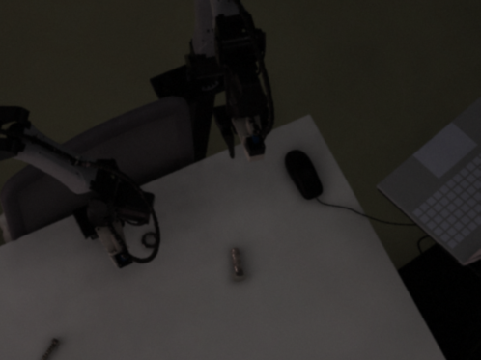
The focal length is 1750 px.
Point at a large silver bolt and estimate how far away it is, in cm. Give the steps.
Location: (238, 263)
Endpoints: (237, 248), (239, 281)
Size in the image = √((239 − 237)² + (281 − 248)²) = 33 px
Physical size ≈ 6.9 cm
Depth = focal length × physical size ÷ size in the image = 1750 × 6.9 ÷ 33 = 365.9 cm
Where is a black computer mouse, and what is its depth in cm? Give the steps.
Location: (298, 176)
Endpoints: (291, 150), (315, 197)
Size in the image = √((315 − 291)² + (197 − 150)²) = 53 px
Physical size ≈ 11.1 cm
Depth = focal length × physical size ÷ size in the image = 1750 × 11.1 ÷ 53 = 366.5 cm
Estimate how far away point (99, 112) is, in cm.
444.1
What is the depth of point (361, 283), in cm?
353.1
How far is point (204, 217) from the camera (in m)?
3.565
